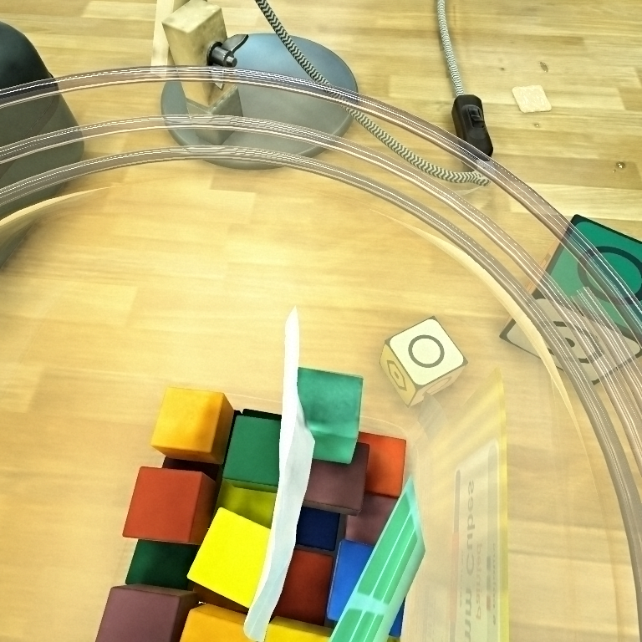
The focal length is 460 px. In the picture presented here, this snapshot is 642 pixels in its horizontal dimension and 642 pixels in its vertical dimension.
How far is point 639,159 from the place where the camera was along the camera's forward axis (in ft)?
1.053

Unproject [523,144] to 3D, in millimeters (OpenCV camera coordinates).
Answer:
(146, -127, 329)

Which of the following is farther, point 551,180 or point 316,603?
point 551,180

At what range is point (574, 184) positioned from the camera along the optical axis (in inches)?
12.22

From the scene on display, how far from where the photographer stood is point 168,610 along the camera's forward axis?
15.2 cm

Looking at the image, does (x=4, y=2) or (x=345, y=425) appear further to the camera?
(x=4, y=2)

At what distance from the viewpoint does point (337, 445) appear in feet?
0.521

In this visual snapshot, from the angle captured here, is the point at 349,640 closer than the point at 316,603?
Yes

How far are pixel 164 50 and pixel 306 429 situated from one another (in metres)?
0.243

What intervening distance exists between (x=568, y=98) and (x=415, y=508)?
1.213 ft

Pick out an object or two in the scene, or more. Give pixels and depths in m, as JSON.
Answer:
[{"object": "red block", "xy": [155, 509], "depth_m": 0.167}, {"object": "orange block", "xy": [198, 423], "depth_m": 0.181}]

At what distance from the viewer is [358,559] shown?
15.9cm

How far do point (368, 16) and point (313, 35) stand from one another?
55 mm

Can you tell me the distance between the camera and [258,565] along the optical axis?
158 millimetres

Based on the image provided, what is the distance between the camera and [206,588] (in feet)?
0.580

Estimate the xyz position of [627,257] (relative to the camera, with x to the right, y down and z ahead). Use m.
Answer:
(0.145, -0.030, 0.217)

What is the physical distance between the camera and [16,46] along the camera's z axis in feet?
0.842
